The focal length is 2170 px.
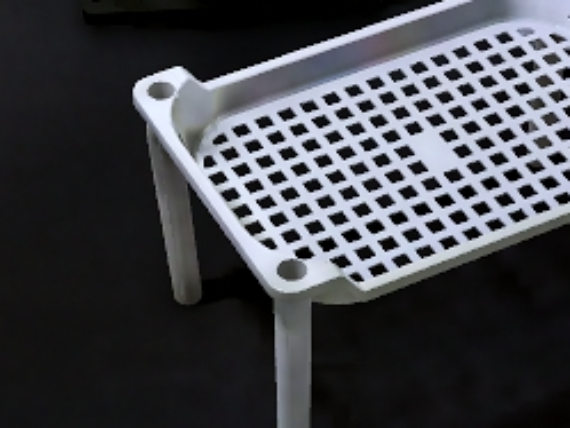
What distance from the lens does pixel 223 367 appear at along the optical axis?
1214 mm

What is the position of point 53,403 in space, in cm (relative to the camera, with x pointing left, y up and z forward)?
(12.7, -10.5, 119.6)

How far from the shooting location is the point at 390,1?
144.8 cm

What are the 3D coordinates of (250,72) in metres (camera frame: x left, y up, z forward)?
(0.019, 0.078, 1.190)

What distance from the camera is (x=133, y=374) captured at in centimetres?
121.1

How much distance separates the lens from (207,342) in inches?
48.34

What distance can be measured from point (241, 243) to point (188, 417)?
156 mm

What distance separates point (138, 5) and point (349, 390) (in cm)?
35.5

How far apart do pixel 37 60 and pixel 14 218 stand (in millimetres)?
148

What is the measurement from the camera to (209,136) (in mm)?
1181

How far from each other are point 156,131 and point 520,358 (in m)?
0.248

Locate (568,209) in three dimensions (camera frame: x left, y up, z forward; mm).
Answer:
(-145, 2, 1109)

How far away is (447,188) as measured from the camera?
1149 mm

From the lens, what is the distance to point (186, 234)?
1.213 metres

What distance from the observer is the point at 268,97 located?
3.940 ft

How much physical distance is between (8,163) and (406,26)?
0.276 meters

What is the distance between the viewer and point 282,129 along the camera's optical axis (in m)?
1.184
